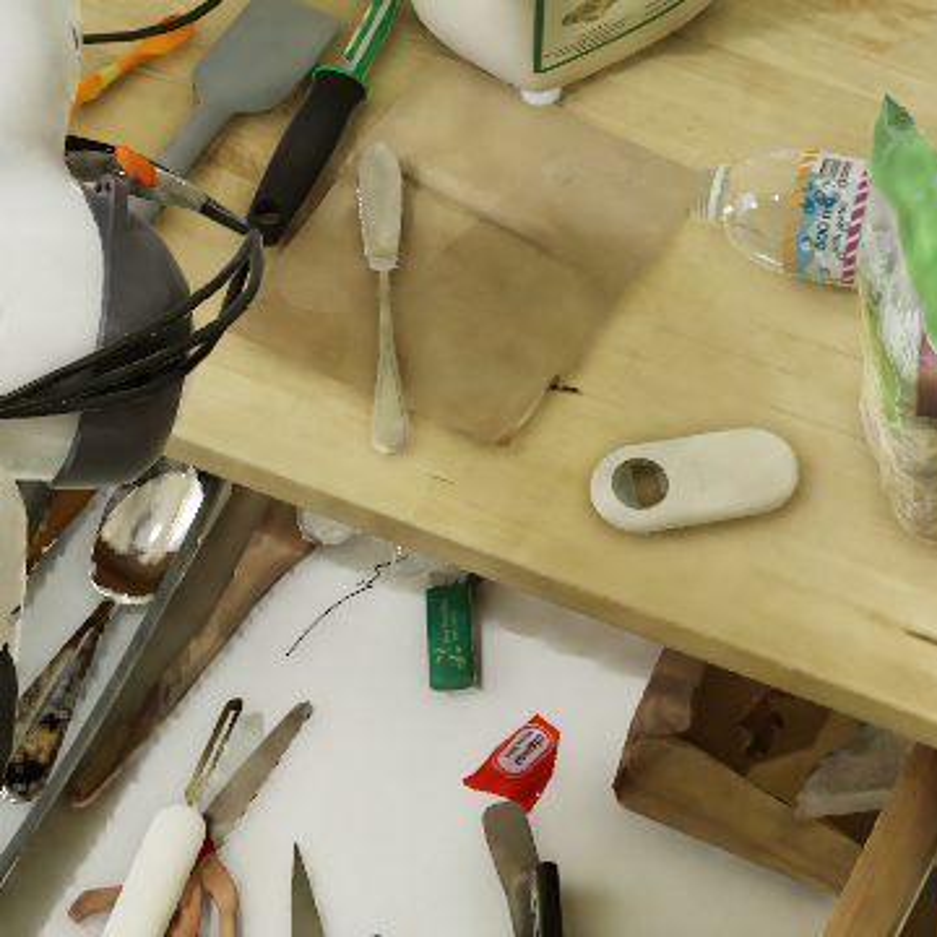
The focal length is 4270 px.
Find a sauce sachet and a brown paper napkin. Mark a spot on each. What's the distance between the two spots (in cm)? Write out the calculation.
Sauce sachet: at (527, 771), depth ≈ 224.7 cm
Brown paper napkin: at (490, 230), depth ≈ 221.4 cm
Difference in the image plane ≈ 28.3 cm
Depth difference = 224.7 - 221.4 = 3.3 cm
Straight-line distance = √(difference in the image plane² + depth difference²) = √(28.3² + 3.3²) = 28.5 cm
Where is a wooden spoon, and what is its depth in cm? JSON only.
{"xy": [269, 560], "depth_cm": 231.9}
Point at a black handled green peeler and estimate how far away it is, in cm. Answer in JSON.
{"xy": [318, 123], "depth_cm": 223.1}
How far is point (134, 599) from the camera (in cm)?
229.1
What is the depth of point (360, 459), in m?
2.133
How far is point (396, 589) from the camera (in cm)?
231.8
